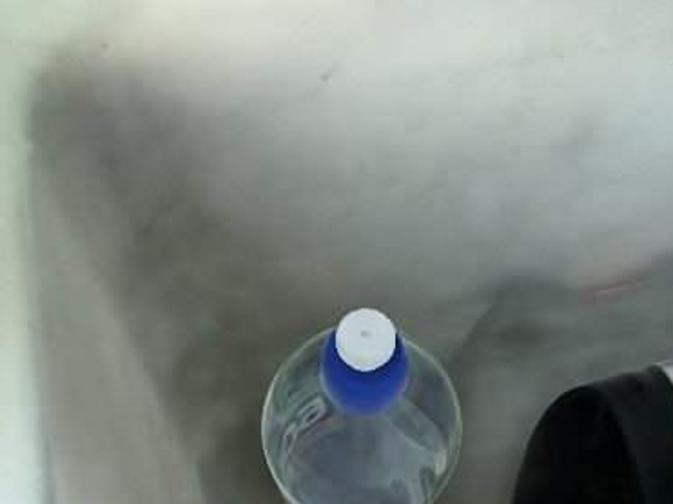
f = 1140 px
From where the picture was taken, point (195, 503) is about 45.5 cm away.
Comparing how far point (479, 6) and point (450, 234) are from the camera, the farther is point (450, 234).
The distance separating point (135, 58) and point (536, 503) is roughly 29.7 cm.
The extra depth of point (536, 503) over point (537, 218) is 8.7 cm.
